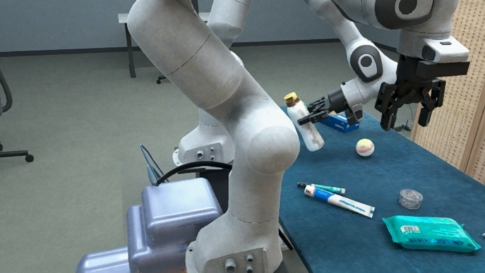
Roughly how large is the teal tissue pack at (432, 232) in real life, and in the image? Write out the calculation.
Physical size ≈ 19.9 cm
Edge pixels: (389, 230), (469, 235)
Apparent size = √((469 − 389)² + (235 − 230)²) = 80 px
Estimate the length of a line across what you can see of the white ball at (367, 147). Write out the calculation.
Physical size ≈ 6.3 cm
Edge pixels: (356, 147), (374, 147)
Apparent size = 374 − 356 = 18 px
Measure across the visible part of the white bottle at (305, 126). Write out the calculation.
Physical size ≈ 19.2 cm
Edge pixels: (292, 101), (317, 149)
Apparent size = √((317 − 292)² + (149 − 101)²) = 54 px
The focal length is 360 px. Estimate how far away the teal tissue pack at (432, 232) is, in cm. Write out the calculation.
Distance = focal length × physical size ÷ apparent size = 360 × 19.9 ÷ 80 = 89.5 cm
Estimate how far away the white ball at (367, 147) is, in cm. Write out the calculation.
Distance = focal length × physical size ÷ apparent size = 360 × 6.3 ÷ 18 = 126.0 cm
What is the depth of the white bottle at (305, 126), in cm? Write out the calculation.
Distance = focal length × physical size ÷ apparent size = 360 × 19.2 ÷ 54 = 128.0 cm
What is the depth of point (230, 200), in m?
0.736
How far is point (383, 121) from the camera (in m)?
0.755
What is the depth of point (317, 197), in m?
1.043
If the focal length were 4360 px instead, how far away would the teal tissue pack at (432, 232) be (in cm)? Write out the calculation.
Distance = focal length × physical size ÷ apparent size = 4360 × 19.9 ÷ 80 = 1084.5 cm
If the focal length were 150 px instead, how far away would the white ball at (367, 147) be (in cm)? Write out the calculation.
Distance = focal length × physical size ÷ apparent size = 150 × 6.3 ÷ 18 = 52.5 cm
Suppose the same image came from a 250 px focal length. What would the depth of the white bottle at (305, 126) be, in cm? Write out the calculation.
Distance = focal length × physical size ÷ apparent size = 250 × 19.2 ÷ 54 = 88.9 cm
